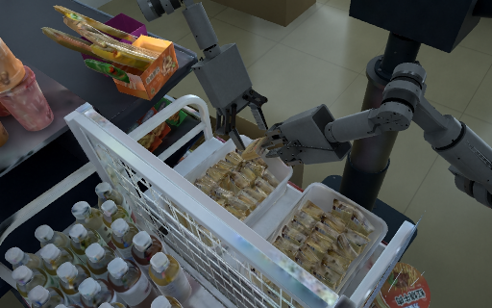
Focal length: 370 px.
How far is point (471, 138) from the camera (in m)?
0.537
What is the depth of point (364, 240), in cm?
82.8
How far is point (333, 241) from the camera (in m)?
0.848
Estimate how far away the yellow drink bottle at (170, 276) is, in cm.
71.5
